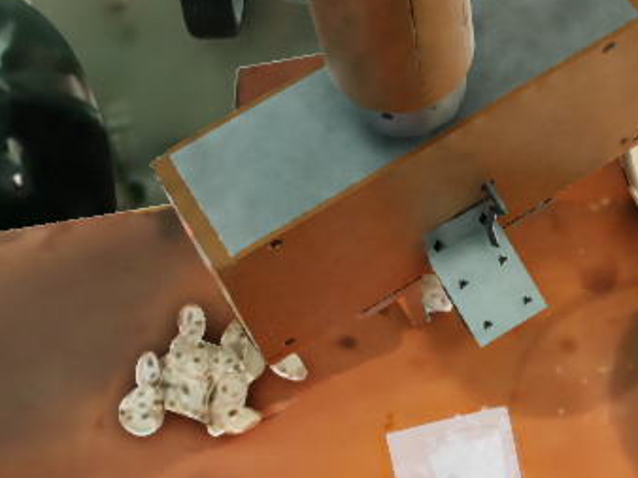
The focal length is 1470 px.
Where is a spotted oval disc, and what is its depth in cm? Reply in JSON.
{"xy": [219, 410], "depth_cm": 57.7}
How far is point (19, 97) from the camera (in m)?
1.035
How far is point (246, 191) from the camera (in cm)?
43.3
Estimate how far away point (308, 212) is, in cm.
42.9
